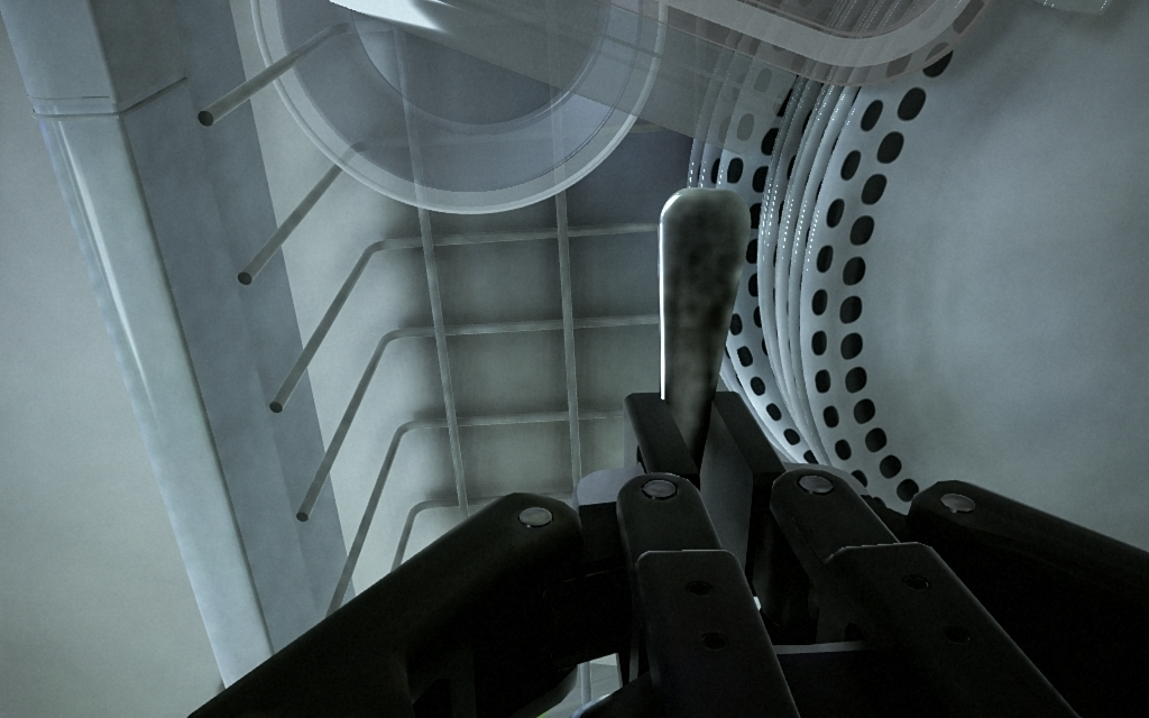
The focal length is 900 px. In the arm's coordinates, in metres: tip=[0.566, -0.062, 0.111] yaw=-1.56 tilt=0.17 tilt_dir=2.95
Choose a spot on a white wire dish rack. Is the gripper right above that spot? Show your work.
White wire dish rack: pixel (236, 344)
Going straight down, the gripper lands at: (624, 192)
Error right in the picture ≈ -0.091 m
Error up in the picture ≈ 0.006 m (measured parallel to the ground, though from here the point appears below the landing spot)
Picture right, in the arm's axes = (cos(yaw), sin(yaw)) = (cos(-1.56), sin(-1.56)) = (0.011, -1.000)
Picture up, in the arm's axes = (-sin(yaw), cos(yaw)) = (1.000, 0.011)
Move = error right * picture right + error up * picture up = -0.091 * (0.011, -1.000) + 0.006 * (1.000, 0.011) = (0.005, 0.091) m
Target = tip + move = (0.566, -0.062) + (0.005, 0.091) = (0.571, 0.029) m
Distance to move = sqrt(0.005^2 + 0.091^2) = 0.091 m
Lined up (within 0.02 m)? 0.091 >= 0.02, so no
